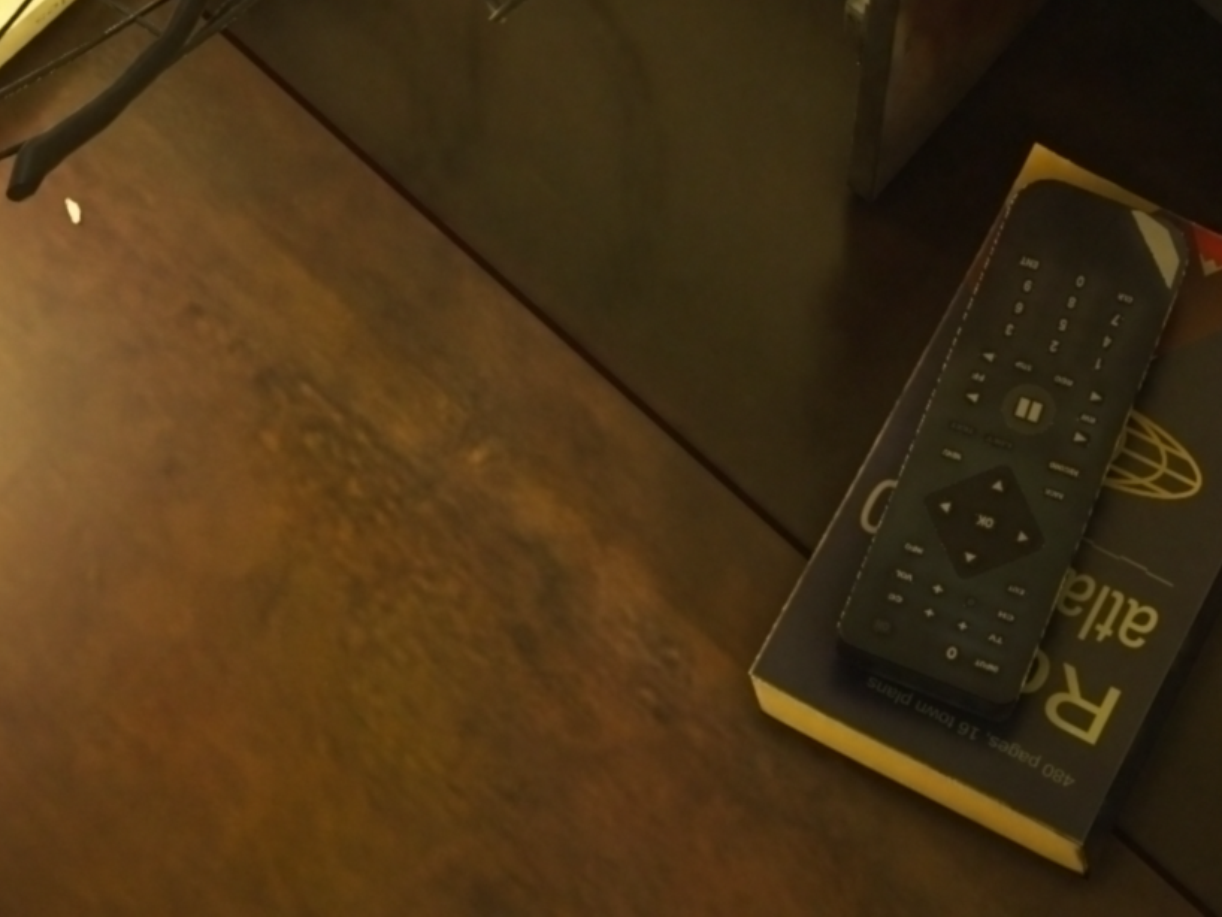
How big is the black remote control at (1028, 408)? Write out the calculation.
Real size ≈ 16.2 cm
Endpoints: (916, 689), (1112, 199)
Apparent size = √((1112 − 916)² + (689 − 199)²) = 528 px
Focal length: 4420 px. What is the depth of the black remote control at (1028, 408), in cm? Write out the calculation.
Distance = focal length × real size ÷ apparent size = 4420 × 16.2 ÷ 528 = 135.6 cm
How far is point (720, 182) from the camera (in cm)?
138.5
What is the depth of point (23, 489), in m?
1.375
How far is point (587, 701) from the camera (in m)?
1.332
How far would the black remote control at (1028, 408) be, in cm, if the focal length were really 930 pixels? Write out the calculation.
Distance = focal length × real size ÷ apparent size = 930 × 16.2 ÷ 528 = 28.5 cm
